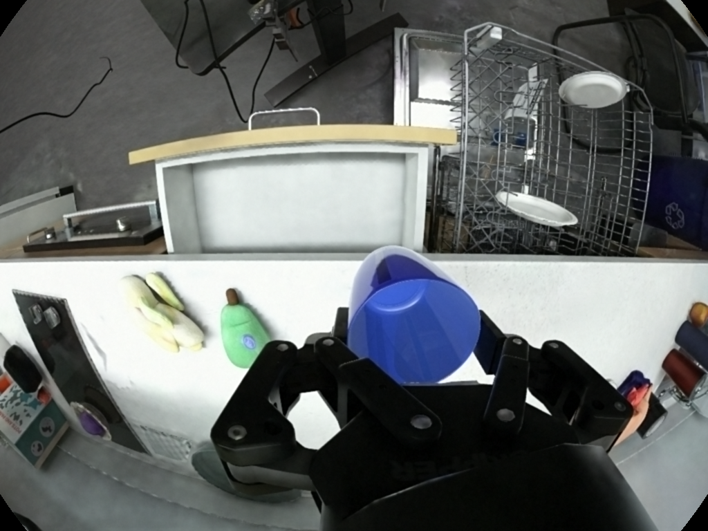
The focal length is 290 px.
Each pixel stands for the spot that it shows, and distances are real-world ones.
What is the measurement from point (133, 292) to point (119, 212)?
714 mm

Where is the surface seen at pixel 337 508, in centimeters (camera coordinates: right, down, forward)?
(-0.3, 5.2, 4.7)

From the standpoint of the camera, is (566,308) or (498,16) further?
(498,16)

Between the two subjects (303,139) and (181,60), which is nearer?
(303,139)

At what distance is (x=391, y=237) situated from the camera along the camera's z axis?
0.489 meters

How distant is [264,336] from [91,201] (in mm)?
1636

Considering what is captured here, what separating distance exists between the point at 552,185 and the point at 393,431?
1.481m

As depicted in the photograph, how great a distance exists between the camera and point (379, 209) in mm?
471

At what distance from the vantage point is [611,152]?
101.9 cm

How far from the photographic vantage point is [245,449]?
0.199ft

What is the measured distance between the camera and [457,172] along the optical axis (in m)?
0.935

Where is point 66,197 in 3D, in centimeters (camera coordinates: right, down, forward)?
(-162.9, -38.6, 103.6)

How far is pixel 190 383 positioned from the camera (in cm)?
41.5

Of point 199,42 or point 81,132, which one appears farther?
point 81,132

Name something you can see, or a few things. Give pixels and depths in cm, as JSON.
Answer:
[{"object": "dark red tumbler", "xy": [669, 359], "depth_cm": 42.3}, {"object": "white plate", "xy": [580, 86], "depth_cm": 39.6}, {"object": "green pear toy", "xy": [245, 337], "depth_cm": 31.7}]

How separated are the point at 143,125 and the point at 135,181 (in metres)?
0.280

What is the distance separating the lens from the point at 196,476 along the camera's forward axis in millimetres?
565

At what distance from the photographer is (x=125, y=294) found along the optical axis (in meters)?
0.308
